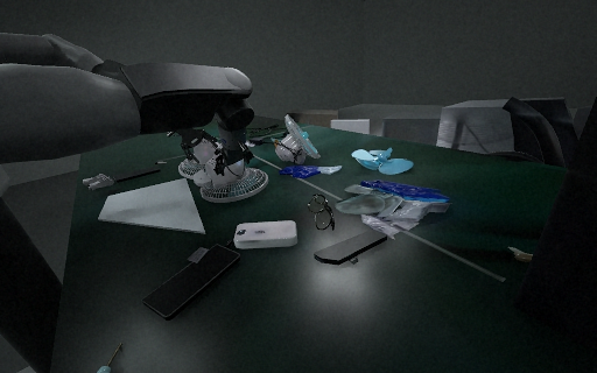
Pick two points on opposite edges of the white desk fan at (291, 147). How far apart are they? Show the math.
True size ≈ 14.9 cm
Edges: (281, 159), (306, 132)
Size in the image = √((306 − 281)² + (159 − 132)²) = 37 px
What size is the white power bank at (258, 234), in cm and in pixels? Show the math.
True size ≈ 13.5 cm
Edges: (234, 236), (297, 233)
Size in the image = √((297 − 234)² + (236 − 233)²) = 63 px
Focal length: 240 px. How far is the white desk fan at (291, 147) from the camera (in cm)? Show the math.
Distance = focal length × true size / size in the image = 240 × 14.9 / 37 = 96.6 cm
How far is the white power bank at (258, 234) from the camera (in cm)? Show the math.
Distance = focal length × true size / size in the image = 240 × 13.5 / 63 = 51.4 cm
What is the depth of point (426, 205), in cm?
54.3
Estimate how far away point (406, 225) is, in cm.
51.8
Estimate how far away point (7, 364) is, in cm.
109.0
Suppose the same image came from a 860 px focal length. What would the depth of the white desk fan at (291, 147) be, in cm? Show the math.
Distance = focal length × true size / size in the image = 860 × 14.9 / 37 = 346.3 cm
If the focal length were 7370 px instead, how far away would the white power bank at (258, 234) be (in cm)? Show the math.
Distance = focal length × true size / size in the image = 7370 × 13.5 / 63 = 1579.3 cm
